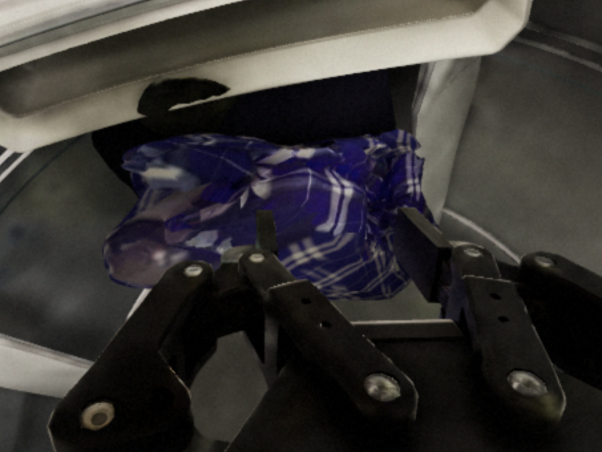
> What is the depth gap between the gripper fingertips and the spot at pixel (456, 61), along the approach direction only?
8.0 in.
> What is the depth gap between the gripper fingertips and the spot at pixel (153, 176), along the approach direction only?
3.6 in.
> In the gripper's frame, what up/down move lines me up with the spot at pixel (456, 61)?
Up by 2.4 in.
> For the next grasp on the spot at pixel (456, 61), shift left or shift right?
Right.
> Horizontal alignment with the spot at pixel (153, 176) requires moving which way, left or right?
Left.
